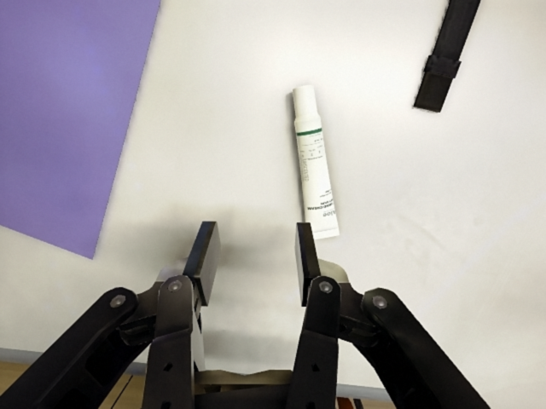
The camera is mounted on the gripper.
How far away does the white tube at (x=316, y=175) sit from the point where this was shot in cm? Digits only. 21.5
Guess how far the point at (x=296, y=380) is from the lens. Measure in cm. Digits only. 6.4
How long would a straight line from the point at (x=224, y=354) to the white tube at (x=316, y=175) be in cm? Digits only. 25.5
